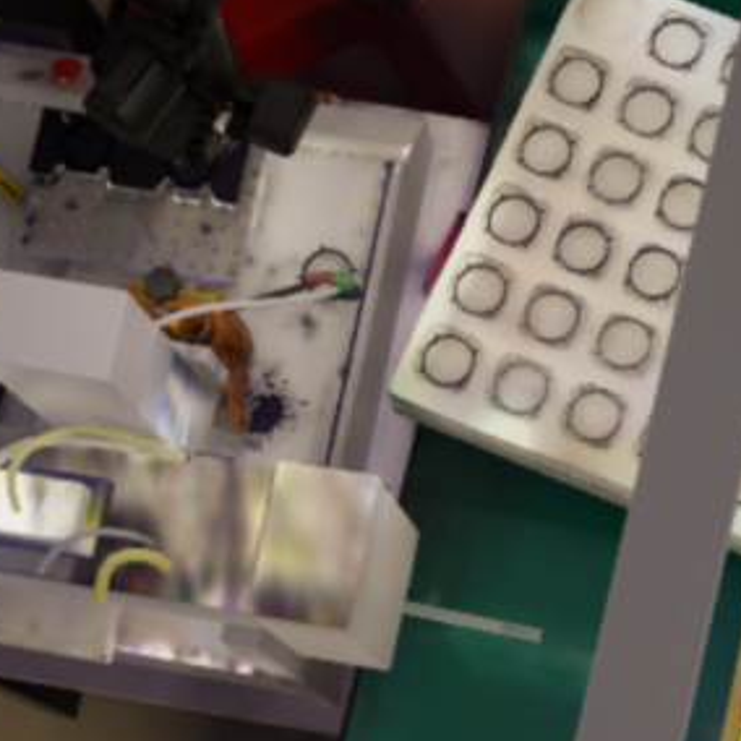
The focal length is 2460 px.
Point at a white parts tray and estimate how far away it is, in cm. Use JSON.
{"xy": [617, 9], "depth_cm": 217.9}
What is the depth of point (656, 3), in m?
2.172
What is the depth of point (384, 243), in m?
2.260
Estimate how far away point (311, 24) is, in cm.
262.8
